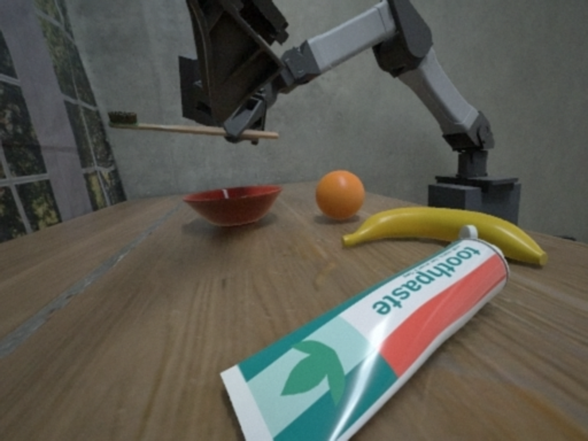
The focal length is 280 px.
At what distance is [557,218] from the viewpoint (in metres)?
1.450

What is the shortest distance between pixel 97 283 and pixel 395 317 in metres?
0.277

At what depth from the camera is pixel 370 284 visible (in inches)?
8.58

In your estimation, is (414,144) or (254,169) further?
(414,144)

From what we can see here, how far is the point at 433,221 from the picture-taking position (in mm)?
288

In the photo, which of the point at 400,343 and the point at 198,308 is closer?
the point at 400,343

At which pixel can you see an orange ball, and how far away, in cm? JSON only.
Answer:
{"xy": [334, 200], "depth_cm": 40.0}

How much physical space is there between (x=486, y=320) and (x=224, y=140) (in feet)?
3.407

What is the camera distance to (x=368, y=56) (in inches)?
43.16

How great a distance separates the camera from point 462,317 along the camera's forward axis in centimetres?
14.0

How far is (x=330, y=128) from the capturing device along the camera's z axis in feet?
3.691

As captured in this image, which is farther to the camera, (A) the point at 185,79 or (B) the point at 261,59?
(A) the point at 185,79

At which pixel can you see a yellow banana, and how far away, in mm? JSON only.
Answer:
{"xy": [440, 223], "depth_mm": 283}

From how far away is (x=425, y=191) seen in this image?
49.91 inches

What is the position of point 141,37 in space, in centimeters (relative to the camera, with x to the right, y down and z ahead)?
(-51.6, -62.2, 94.0)

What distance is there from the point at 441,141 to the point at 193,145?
105.4 centimetres

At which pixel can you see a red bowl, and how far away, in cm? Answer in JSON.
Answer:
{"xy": [222, 204], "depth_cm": 39.7}

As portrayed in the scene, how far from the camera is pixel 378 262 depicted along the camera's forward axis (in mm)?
259

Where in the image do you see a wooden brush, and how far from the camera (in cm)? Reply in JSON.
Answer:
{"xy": [128, 122], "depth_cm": 30.2}

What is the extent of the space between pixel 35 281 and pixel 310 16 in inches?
45.37

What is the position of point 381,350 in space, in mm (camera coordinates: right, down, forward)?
(38, 56, 119)
